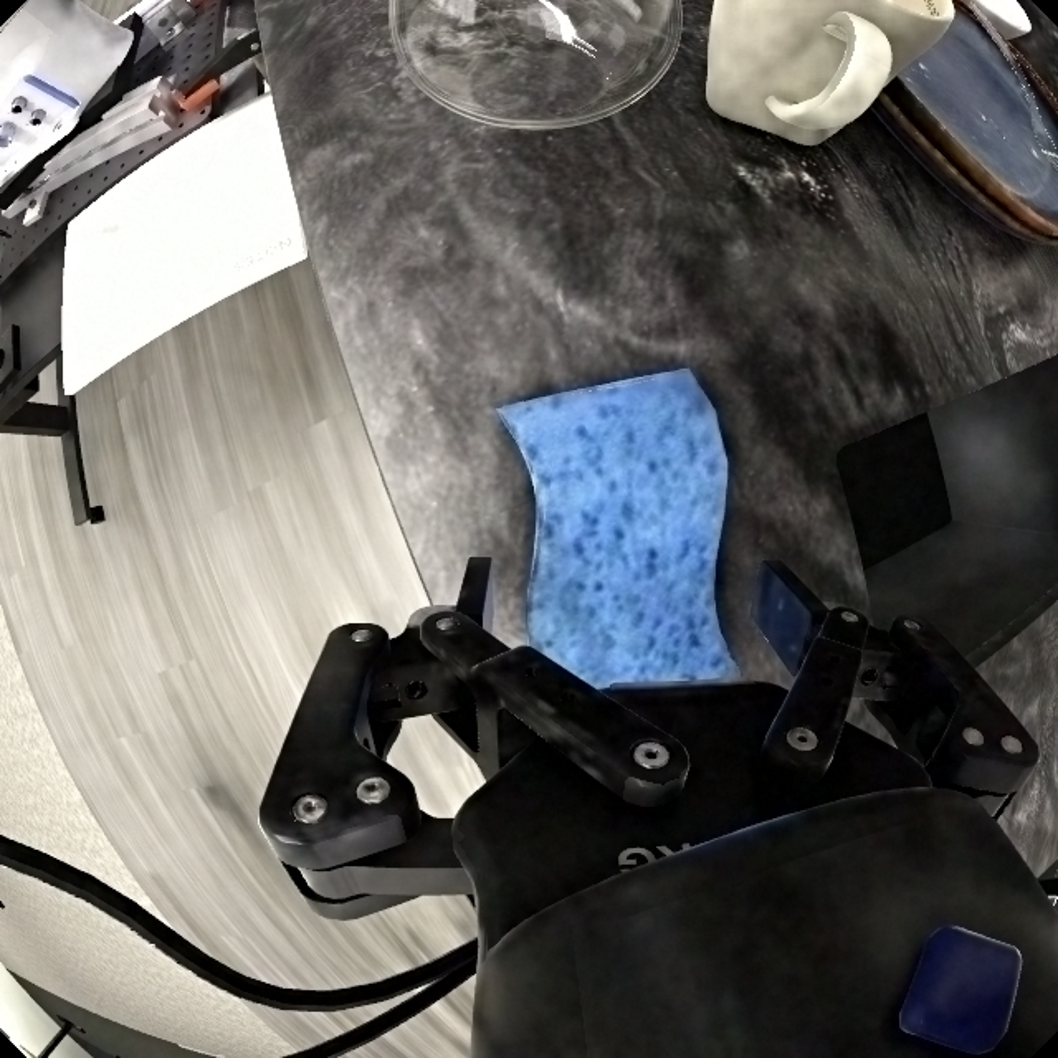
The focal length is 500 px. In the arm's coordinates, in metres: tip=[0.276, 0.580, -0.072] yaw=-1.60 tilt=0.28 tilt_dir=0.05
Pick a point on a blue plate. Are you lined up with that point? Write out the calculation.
Blue plate: at (956, 184)
Where the gripper would land: (614, 559)
Gap right in the image ≈ 0.184 m
Gap up in the image ≈ 0.194 m
Image right, in the arm's axes = (cos(yaw), sin(yaw)) = (cos(-1.60), sin(-1.60)) = (-0.029, -1.000)
Image up, in the arm's axes = (-sin(yaw), cos(yaw)) = (1.000, -0.029)
Move = gap right * image right + gap up * image up = 0.184 * (-0.029, -1.000) + 0.194 * (1.000, -0.029) = (0.189, -0.190) m
New position = tip + move = (0.276, 0.580) + (0.189, -0.190) = (0.465, 0.390) m
Distance to move = sqrt(0.189^2 + (-0.190)^2) = 0.268 m
Lined up (within 0.02 m)? 0.268 >= 0.02, so no
